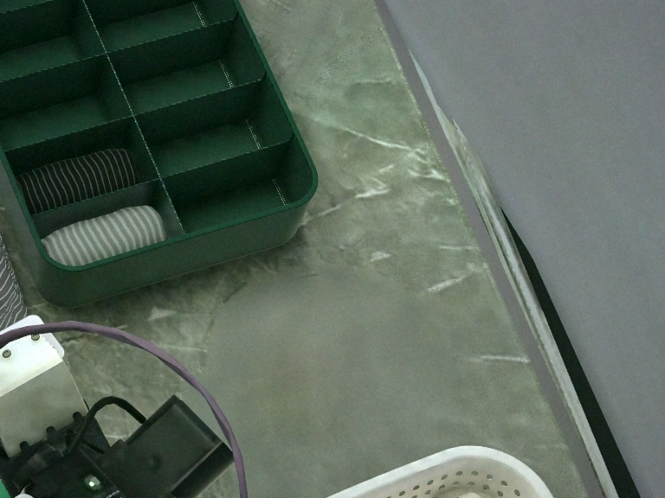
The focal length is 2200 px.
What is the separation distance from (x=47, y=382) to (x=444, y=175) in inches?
21.49

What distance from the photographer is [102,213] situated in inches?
69.35

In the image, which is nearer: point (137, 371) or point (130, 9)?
point (137, 371)

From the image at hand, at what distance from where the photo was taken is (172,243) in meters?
1.705

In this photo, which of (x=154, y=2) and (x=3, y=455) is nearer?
(x=3, y=455)

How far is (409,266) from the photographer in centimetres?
184.1

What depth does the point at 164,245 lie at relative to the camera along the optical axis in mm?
1703

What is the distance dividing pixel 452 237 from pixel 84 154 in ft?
1.043

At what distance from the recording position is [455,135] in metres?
1.930

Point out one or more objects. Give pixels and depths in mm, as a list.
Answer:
- white plastic basket [472,458]: 1690 mm

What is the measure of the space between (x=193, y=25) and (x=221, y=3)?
5.1 centimetres

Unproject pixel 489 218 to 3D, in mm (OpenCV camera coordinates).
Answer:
(136, -27, 1903)

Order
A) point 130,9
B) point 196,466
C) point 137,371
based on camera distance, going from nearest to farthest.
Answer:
point 196,466 < point 137,371 < point 130,9

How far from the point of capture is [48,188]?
1748 mm

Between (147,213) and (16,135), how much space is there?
0.141 meters

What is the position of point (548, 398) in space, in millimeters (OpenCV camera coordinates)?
(178, 123, 1821)

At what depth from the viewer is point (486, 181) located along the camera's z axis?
1908 mm

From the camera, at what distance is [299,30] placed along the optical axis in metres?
1.915
